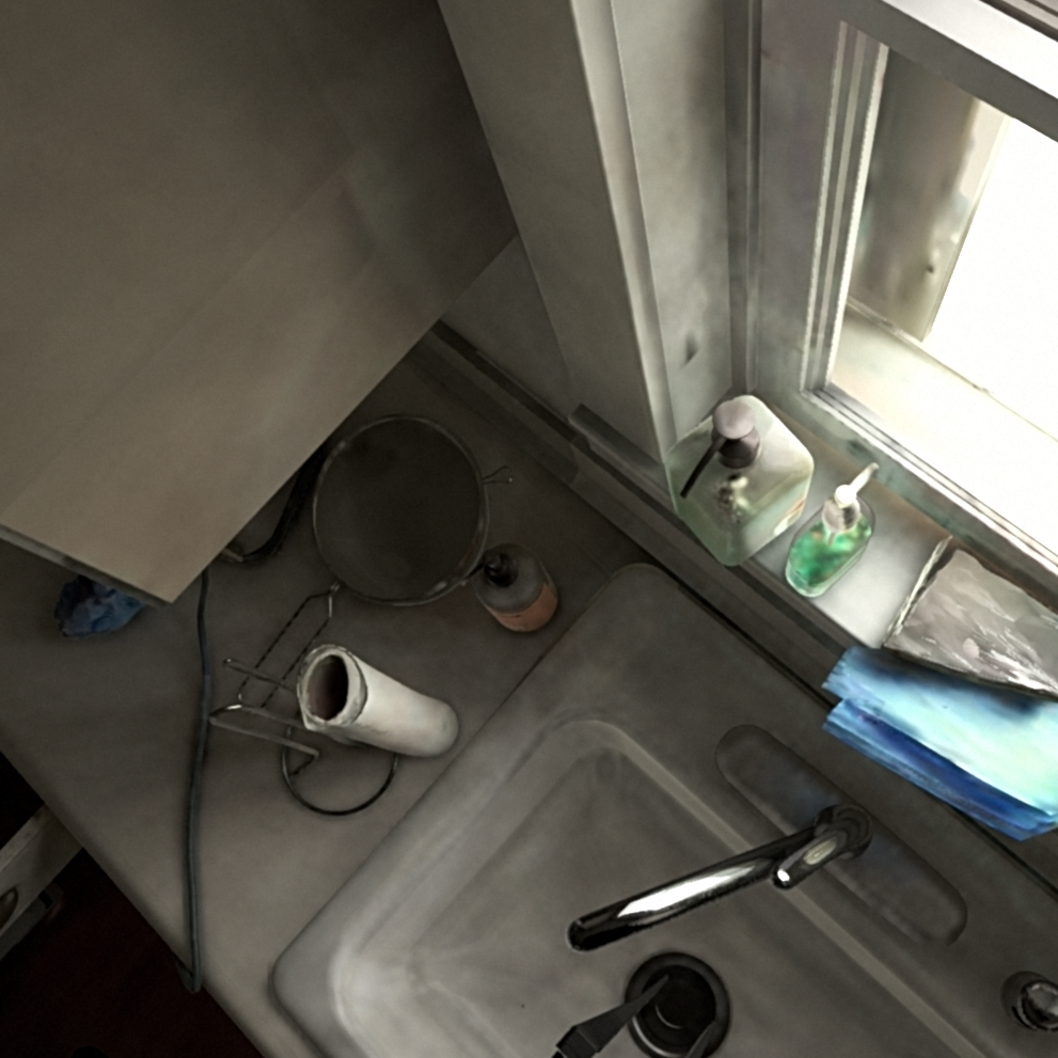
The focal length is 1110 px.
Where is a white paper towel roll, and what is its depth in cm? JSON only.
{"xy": [346, 681], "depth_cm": 91.6}
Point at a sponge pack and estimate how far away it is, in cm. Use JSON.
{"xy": [942, 632], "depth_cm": 78.0}
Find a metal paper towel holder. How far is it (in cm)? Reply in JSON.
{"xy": [306, 762], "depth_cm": 111.8}
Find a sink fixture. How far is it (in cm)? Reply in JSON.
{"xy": [926, 915], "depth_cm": 96.7}
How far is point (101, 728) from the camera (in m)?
1.175
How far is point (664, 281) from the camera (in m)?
0.641
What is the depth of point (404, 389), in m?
1.228
